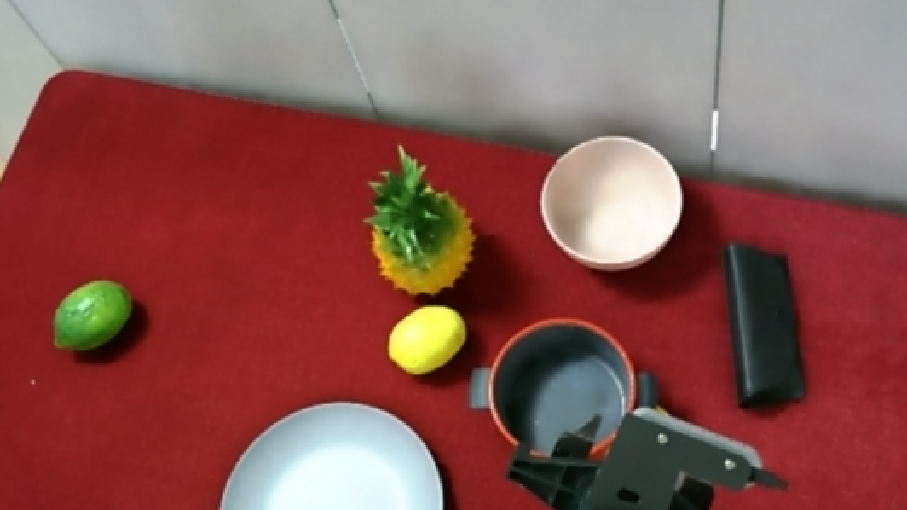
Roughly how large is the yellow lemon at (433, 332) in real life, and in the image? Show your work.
Real size ~ 7.7 cm
Edge pixels: (400, 365), (455, 311)
Size in the image = sqrt((455 - 400)**2 + (365 - 311)**2) = 77 px
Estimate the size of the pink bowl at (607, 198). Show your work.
Real size ~ 14.6 cm
Edge pixels: (550, 234), (673, 172)
Size in the image = sqrt((673 - 550)**2 + (234 - 172)**2) = 138 px
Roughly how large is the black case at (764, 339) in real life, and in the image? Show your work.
Real size ~ 16.8 cm
Edge pixels: (755, 247), (772, 405)
Size in the image = sqrt((772 - 755)**2 + (405 - 247)**2) = 159 px
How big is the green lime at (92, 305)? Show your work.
Real size ~ 6.7 cm
Edge pixels: (92, 283), (92, 347)
Size in the image = 347 - 283 = 64 px
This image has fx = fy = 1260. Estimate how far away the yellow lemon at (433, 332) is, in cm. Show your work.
Depth = focal length * real size / size in the image = 1260 * 7.7 / 77 = 126.0 cm
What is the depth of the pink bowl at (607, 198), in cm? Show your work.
Depth = focal length * real size / size in the image = 1260 * 14.6 / 138 = 133.3 cm
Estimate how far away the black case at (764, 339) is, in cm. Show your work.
Depth = focal length * real size / size in the image = 1260 * 16.8 / 159 = 133.1 cm
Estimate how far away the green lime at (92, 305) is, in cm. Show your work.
Depth = focal length * real size / size in the image = 1260 * 6.7 / 64 = 131.9 cm
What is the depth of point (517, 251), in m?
1.38
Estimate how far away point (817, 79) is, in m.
1.23
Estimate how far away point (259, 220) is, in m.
1.41
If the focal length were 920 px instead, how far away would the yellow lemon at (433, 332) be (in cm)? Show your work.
Depth = focal length * real size / size in the image = 920 * 7.7 / 77 = 92.0 cm
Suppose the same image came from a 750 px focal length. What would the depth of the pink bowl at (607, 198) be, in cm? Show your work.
Depth = focal length * real size / size in the image = 750 * 14.6 / 138 = 79.3 cm
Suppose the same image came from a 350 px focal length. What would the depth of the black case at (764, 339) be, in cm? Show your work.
Depth = focal length * real size / size in the image = 350 * 16.8 / 159 = 37.0 cm
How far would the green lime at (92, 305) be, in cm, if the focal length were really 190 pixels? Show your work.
Depth = focal length * real size / size in the image = 190 * 6.7 / 64 = 19.9 cm
